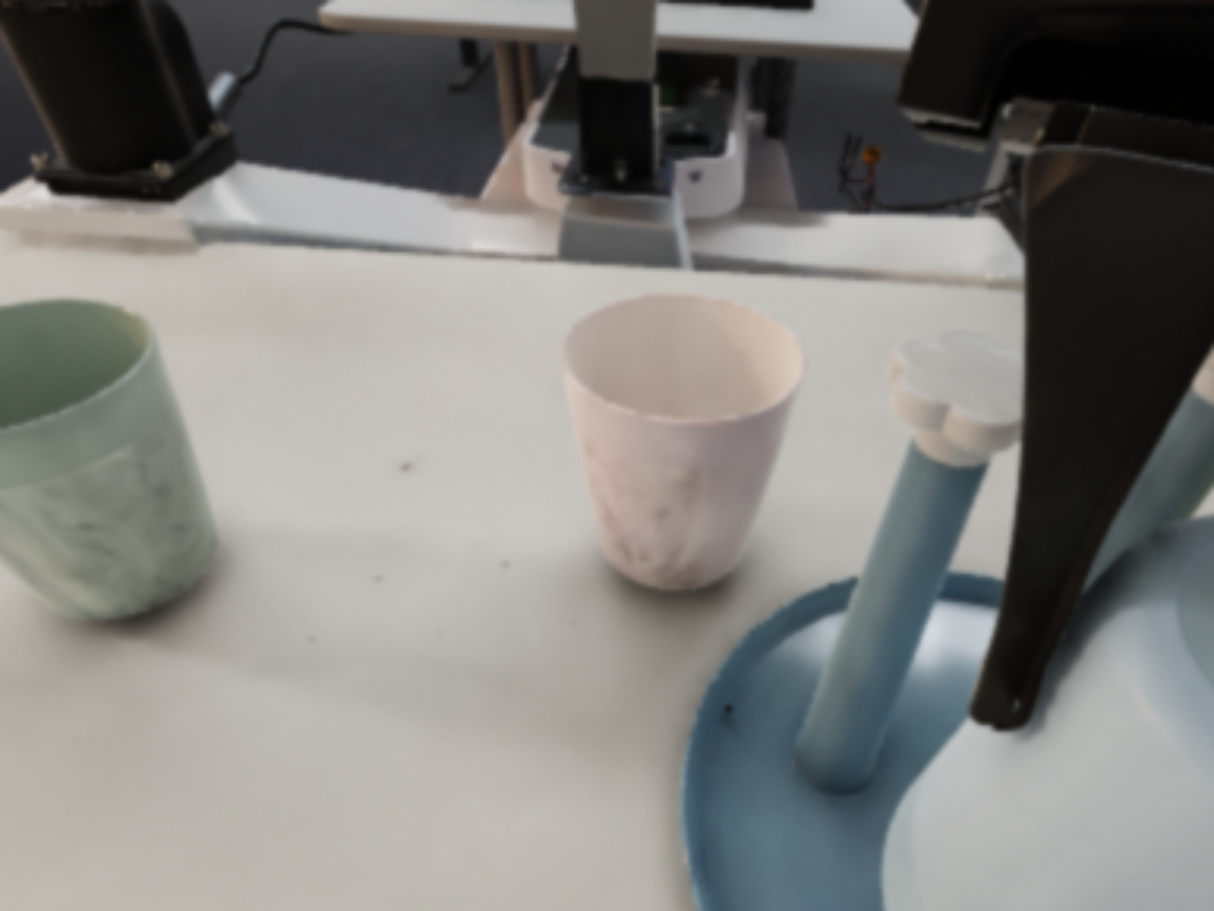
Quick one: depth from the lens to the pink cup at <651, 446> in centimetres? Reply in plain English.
The z-distance from the camera to the pink cup at <651, 446> is 21.8 cm.

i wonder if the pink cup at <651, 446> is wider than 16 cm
no

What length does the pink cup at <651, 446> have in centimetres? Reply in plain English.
The overall length of the pink cup at <651, 446> works out to 10.0 cm.

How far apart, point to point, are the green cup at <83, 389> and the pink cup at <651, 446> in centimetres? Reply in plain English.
The distance of the green cup at <83, 389> from the pink cup at <651, 446> is about 20.0 cm.

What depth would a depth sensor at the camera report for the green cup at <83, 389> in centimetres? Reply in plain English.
The z-distance from the camera to the green cup at <83, 389> is 25.9 cm.

